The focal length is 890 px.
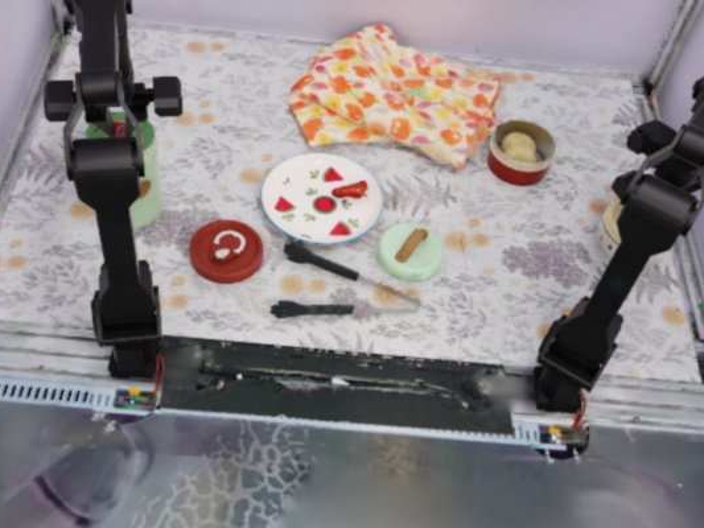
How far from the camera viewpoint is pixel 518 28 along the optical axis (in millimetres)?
1757

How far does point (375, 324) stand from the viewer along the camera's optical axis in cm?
136.3

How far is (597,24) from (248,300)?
35.78 inches

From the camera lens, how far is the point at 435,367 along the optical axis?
1.325 metres

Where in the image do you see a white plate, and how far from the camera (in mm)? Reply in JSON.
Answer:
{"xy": [309, 198], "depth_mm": 1497}

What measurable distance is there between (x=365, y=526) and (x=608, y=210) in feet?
2.200

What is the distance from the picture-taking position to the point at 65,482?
115.3 centimetres

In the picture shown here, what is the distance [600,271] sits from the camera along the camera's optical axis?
147.6 centimetres

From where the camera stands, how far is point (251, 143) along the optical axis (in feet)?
5.170

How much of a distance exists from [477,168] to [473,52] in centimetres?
33.5

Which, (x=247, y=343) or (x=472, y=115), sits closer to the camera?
(x=247, y=343)

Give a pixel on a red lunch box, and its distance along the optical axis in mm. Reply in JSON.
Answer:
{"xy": [497, 165], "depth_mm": 1565}

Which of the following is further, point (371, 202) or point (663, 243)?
point (371, 202)

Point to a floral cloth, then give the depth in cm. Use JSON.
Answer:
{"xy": [369, 106], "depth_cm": 159.9}

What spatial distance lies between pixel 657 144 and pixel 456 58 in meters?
0.615

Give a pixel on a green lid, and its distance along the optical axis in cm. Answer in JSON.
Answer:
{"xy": [418, 255], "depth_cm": 142.5}

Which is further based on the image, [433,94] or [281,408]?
[433,94]

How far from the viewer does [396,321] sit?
4.495 feet

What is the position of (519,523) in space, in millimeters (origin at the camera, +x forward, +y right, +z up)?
(1184, 223, -345)

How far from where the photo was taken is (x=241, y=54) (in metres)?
1.721

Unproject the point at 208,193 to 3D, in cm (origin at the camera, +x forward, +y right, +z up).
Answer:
(149.2, -24.2, 11.9)
